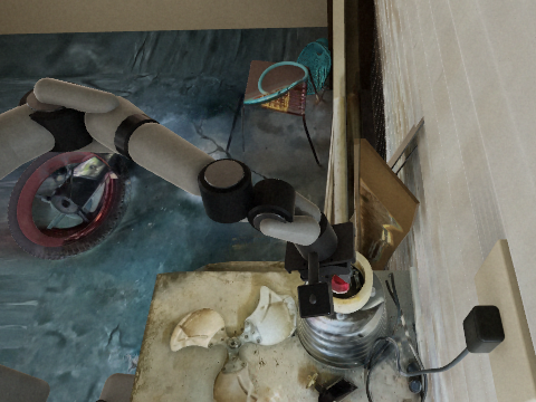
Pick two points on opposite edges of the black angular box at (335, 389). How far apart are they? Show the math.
Physical size ≈ 8.3 cm
Edge pixels: (306, 386), (353, 391)
Size in the image = sqrt((353 - 306)^2 + (391 - 386)^2) = 47 px
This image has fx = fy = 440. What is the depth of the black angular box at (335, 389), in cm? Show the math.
Depth = focal length * physical size / size in the image = 440 * 8.3 / 47 = 77.7 cm
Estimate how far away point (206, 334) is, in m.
0.84
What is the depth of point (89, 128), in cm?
60.5
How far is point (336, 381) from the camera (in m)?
0.80
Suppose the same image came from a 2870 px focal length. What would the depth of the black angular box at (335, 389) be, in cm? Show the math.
Depth = focal length * physical size / size in the image = 2870 * 8.3 / 47 = 506.8 cm
